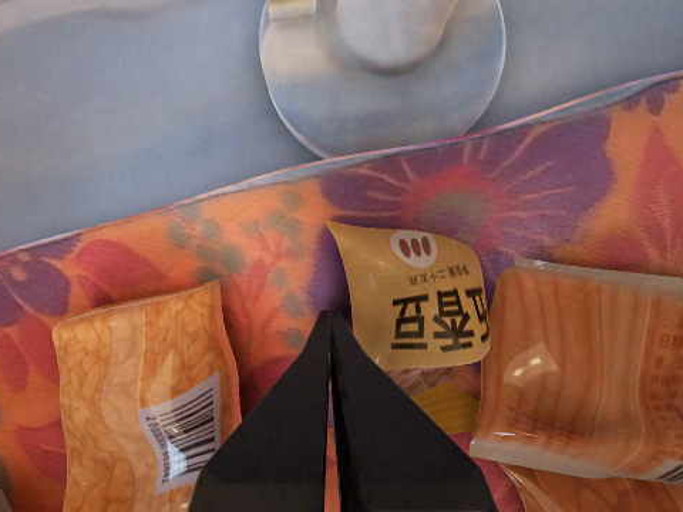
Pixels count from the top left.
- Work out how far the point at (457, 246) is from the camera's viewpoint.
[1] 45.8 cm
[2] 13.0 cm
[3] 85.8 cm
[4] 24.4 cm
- 2
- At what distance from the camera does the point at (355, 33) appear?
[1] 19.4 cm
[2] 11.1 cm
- 2
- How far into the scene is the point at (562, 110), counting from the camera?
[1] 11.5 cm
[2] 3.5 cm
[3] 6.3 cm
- 1
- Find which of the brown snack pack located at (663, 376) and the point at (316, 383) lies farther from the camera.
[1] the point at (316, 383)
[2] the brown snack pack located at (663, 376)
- 2
